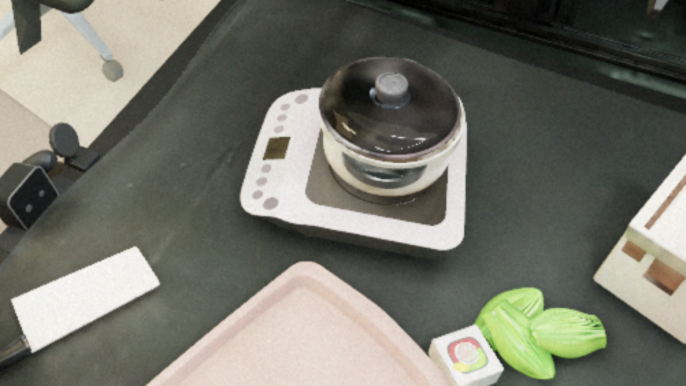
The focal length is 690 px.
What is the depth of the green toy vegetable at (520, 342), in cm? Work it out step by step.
Physical size ≈ 2.7 cm
Endpoints: (500, 355), (532, 336)
Apparent size = √((532 − 500)² + (355 − 336)²) = 37 px
Distance from the camera = focal length × physical size ÷ apparent size = 690 × 2.7 ÷ 37 = 50.4 cm
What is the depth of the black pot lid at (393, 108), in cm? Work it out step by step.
Physical size ≈ 11.3 cm
Endpoints: (319, 108), (461, 108)
Apparent size = 461 − 319 = 142 px
Distance from the camera = focal length × physical size ÷ apparent size = 690 × 11.3 ÷ 142 = 54.9 cm
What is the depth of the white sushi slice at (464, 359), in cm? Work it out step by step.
Physical size ≈ 3.8 cm
Endpoints: (444, 373), (488, 345)
Apparent size = √((488 − 444)² + (373 − 345)²) = 52 px
Distance from the camera = focal length × physical size ÷ apparent size = 690 × 3.8 ÷ 52 = 50.4 cm
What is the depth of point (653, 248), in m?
0.466
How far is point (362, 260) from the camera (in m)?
0.566
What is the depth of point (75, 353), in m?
0.515
